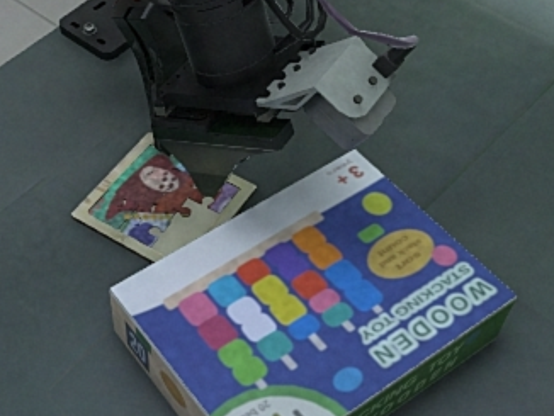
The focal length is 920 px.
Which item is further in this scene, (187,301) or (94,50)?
(94,50)

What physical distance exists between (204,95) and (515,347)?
0.29m

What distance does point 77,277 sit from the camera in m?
0.70

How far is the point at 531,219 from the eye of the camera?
30.13 inches

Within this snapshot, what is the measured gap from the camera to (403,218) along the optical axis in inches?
26.86

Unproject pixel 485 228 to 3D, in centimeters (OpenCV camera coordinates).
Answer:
(16.4, 1.6, 75.6)

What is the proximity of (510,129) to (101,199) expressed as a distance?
0.36m

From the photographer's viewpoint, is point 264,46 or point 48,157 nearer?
point 264,46

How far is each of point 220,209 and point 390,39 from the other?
27.8cm

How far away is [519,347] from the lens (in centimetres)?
69.1

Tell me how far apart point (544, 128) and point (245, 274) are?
1.098 ft

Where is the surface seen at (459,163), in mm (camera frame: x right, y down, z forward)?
(152, -37, 797)

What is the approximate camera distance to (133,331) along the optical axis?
2.056 feet

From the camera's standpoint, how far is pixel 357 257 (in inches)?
25.88

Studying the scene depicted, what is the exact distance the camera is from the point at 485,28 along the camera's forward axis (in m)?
0.91

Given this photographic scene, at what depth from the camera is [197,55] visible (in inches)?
23.08

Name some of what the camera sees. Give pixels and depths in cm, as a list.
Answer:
- stacking toy box (257, 292): 63.3 cm

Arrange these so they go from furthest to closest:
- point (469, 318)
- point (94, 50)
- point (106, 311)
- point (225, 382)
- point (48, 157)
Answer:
point (94, 50)
point (48, 157)
point (106, 311)
point (469, 318)
point (225, 382)
